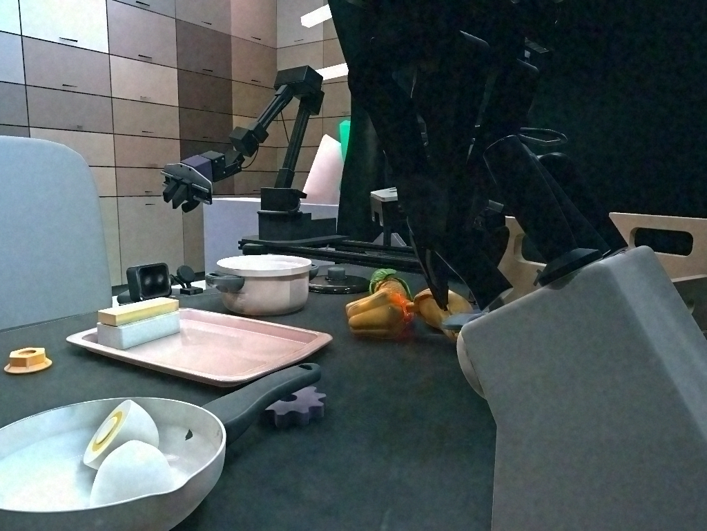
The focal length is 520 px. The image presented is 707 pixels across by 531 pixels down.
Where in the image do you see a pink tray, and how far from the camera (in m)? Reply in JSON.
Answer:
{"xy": [205, 339], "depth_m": 0.516}

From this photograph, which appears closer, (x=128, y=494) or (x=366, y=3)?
(x=366, y=3)

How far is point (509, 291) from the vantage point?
212mm

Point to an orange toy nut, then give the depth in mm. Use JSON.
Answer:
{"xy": [34, 355], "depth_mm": 434}

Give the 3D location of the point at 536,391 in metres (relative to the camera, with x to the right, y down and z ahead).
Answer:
(0.068, 0.047, 0.193)

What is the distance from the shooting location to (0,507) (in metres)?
0.198

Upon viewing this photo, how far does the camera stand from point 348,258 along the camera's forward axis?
102.4 cm

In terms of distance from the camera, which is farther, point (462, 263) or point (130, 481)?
point (130, 481)

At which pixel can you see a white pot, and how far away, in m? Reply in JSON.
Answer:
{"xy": [272, 290], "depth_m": 0.606}

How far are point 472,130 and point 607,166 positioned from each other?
2.749 feet

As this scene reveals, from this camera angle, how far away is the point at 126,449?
24.7cm

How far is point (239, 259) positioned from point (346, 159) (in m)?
0.704

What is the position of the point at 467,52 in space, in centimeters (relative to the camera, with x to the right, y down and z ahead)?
(3.8, -7.1, 17.6)

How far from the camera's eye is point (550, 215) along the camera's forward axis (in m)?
0.188

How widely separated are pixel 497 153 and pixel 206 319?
1.482 ft

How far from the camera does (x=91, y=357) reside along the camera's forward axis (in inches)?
18.47

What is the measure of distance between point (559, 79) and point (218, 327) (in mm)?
842

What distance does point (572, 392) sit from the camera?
185 mm

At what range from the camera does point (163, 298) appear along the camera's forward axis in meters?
0.548

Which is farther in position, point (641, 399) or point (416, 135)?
point (416, 135)
